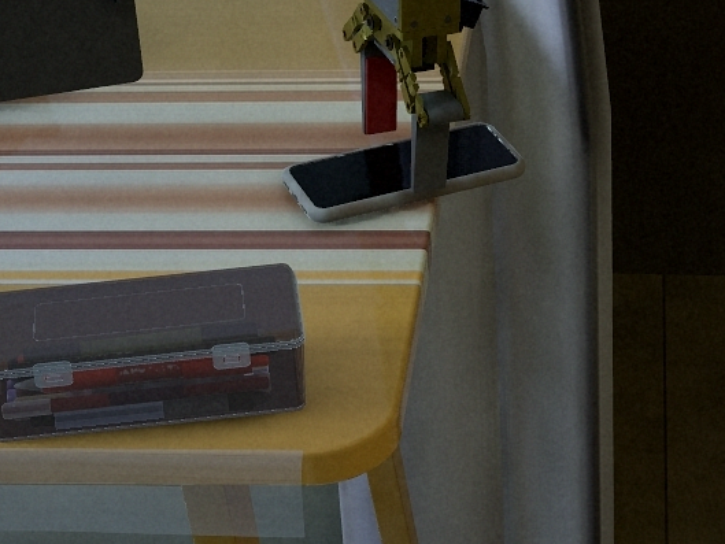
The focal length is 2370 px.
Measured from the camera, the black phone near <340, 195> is 1.56 meters away.
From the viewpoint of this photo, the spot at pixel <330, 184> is 1.57 meters away.
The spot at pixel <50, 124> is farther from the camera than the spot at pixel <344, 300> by 0.23 meters.
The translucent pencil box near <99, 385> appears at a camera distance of 1.34 meters.
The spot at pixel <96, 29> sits 0.81 meters from the camera.
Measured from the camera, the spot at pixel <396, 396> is 1.37 meters away.
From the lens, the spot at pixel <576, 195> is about 1.87 meters away.
